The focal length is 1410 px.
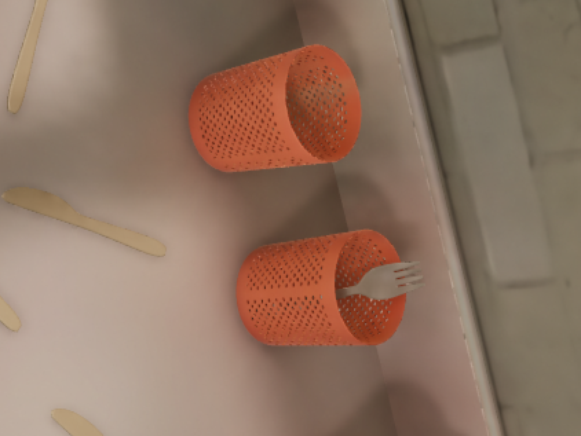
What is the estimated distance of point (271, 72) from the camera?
3.540 ft

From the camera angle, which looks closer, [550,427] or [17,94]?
[17,94]

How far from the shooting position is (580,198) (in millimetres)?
1143

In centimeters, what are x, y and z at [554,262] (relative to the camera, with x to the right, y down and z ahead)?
(21.9, 3.7, 117.3)

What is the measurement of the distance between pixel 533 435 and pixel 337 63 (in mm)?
374

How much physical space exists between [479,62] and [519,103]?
4.9 centimetres

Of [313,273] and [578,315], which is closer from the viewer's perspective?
[313,273]

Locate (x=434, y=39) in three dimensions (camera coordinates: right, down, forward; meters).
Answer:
(0.121, -0.151, 1.191)

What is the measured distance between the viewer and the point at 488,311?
1.228 m

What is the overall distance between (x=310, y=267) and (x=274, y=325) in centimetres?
6.4

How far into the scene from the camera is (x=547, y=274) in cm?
118.0

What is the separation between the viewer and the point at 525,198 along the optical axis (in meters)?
1.175

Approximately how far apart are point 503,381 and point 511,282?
94 millimetres

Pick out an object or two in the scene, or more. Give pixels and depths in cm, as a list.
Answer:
- cream knife [76, 428]: 101.6 cm
- orange cup [285, 267]: 112.2 cm
- fork [373, 285]: 114.7 cm

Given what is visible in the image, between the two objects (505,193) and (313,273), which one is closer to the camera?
(313,273)

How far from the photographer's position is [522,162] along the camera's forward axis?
1168 mm

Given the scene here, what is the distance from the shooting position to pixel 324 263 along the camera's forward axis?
3.588ft

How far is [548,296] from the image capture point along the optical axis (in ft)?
3.888
